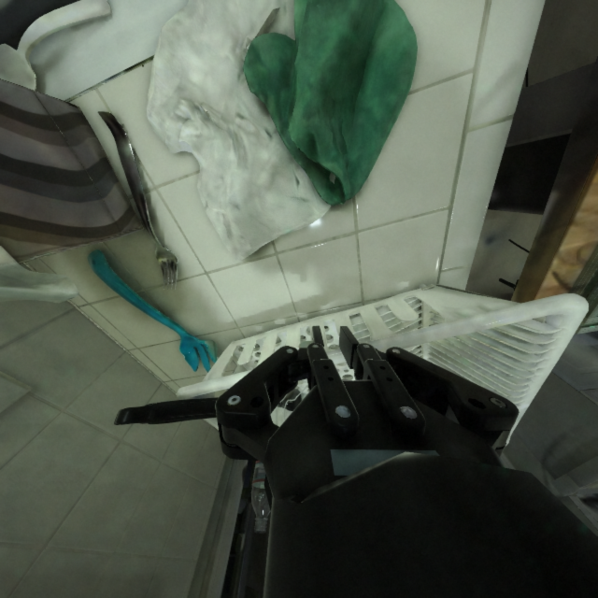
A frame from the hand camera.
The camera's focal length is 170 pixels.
> Could you figure out which of the green cloth at column 364, row 92 and the silver fork at column 137, row 194 is farther away?
silver fork
> Point column 542, row 209 — depth, in m? Round it. Digits only.
0.30
> depth of point column 176, row 489
Give it in m. Round it. Digits only.
0.39
> Looking at this photo, what's the depth of the black handled utensil at column 185, row 410, in m? Round it. Digits only.
0.22
> Guess how far the teal plastic salad fork at column 116, row 282 is from the lens. Give it in m. Round it. Digits only.
0.25
